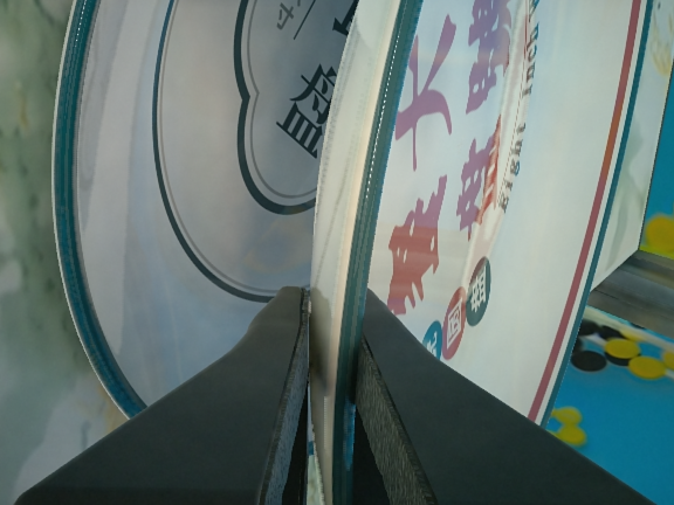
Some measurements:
Is the separation between the spot at (392, 32) and the camera under 25 cm? (yes/no)
Yes.
Work out how far the spot at (654, 64) is from the spot at (96, 202). Report lengths in centimetres.
The straight-line distance between the spot at (654, 64) and the spot at (96, 202) is 32.0 cm.
What's the camera's distance to the spot at (654, 64) (centimetres)?
Measured from the camera, the spot at (654, 64) is 44.7 cm away.
